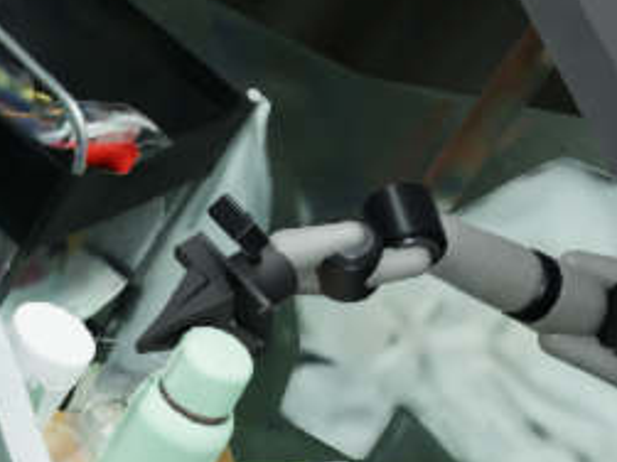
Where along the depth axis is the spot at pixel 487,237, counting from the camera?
2.55 m

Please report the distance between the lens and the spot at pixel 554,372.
3.75 m

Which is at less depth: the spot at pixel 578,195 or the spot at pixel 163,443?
the spot at pixel 163,443

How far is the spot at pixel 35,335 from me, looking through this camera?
2.30 m

